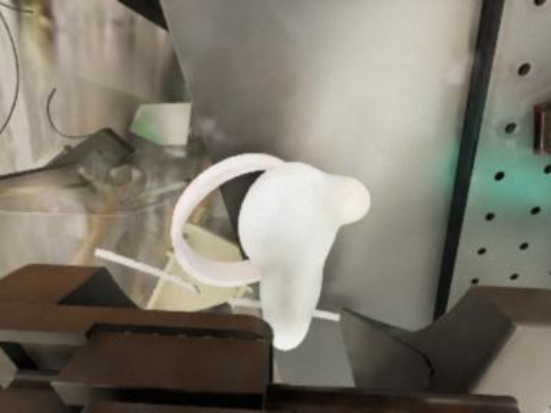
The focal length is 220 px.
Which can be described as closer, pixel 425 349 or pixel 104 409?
pixel 104 409

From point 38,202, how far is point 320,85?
0.88 metres

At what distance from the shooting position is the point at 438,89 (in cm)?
11.0

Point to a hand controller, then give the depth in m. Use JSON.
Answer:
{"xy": [300, 205], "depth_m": 0.096}

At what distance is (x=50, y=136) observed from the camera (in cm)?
88.2

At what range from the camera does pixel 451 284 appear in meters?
0.15

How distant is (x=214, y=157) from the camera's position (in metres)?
0.13

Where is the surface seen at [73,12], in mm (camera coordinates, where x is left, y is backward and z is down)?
(615, -713, -599)

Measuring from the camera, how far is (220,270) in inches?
5.25

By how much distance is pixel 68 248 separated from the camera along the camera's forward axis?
1106 mm

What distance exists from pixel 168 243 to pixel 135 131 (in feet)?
1.73

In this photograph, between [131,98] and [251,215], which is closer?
[251,215]

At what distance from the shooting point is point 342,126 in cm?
12.1

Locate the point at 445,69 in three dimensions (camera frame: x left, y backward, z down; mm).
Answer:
(-86, -106, -69)

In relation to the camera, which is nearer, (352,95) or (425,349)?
(425,349)

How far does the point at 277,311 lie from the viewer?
4.86 inches

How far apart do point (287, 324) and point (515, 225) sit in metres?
0.15

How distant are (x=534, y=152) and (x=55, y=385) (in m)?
0.19
